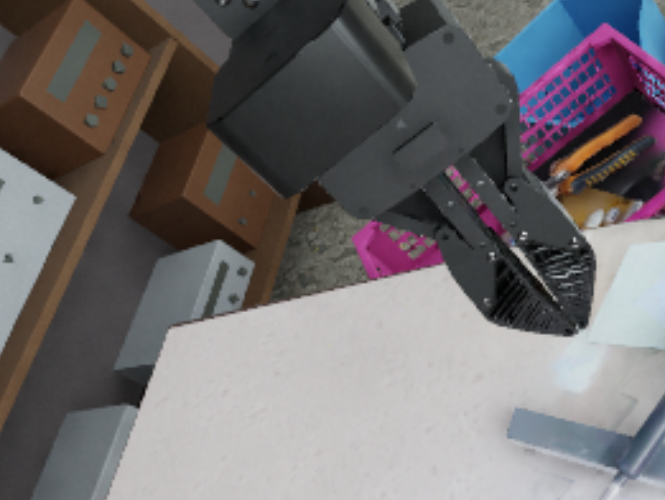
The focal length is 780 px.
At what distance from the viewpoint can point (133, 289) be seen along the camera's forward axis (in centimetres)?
200.9

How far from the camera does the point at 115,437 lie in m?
1.56

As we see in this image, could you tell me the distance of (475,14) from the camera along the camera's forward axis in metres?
2.22

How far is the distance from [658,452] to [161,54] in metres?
1.57

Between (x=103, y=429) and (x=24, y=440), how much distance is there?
247 millimetres

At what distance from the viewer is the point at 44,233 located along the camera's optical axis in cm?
156.0

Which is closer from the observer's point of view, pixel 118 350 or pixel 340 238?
pixel 118 350

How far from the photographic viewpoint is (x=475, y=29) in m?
2.18

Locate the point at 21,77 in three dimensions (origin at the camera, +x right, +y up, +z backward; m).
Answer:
(-0.606, 0.338, -1.584)

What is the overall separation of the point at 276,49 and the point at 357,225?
187.1cm

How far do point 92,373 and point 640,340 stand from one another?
5.417 ft

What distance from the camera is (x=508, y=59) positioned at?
1.30 meters

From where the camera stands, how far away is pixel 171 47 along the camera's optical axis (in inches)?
69.76

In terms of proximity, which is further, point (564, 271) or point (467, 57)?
point (564, 271)

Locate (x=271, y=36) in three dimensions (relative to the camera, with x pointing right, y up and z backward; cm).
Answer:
(-1.6, 5.6, -20.7)

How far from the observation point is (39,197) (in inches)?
61.08

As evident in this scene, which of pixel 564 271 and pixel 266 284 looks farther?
pixel 266 284
